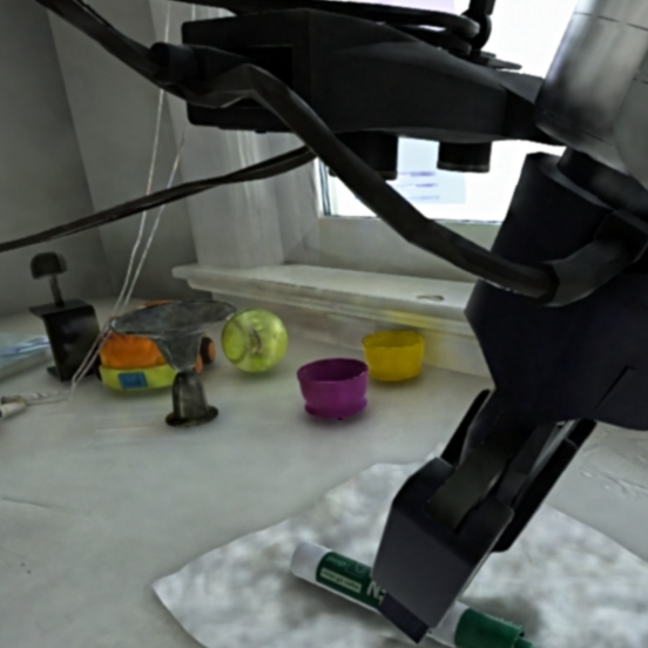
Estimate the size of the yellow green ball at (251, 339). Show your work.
True span ≈ 6.3 cm
Opposite edges: (220, 339), (287, 339)
Span in pixels = 287 - 220 = 67 px
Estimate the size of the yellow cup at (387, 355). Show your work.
True span ≈ 5.3 cm
Opposite edges: (365, 355), (422, 355)
Span in pixels = 422 - 365 = 57 px
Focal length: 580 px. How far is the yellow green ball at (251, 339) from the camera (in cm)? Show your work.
Depth = focal length × true span / span in pixels = 580 × 6.3 / 67 = 54.5 cm
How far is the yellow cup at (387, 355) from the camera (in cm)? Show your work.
Depth = focal length × true span / span in pixels = 580 × 5.3 / 57 = 53.9 cm
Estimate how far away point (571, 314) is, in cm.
13.8
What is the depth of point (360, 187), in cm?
7.9
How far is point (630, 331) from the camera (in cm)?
13.7
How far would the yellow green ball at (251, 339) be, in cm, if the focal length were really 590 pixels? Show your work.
Depth = focal length × true span / span in pixels = 590 × 6.3 / 67 = 55.5 cm
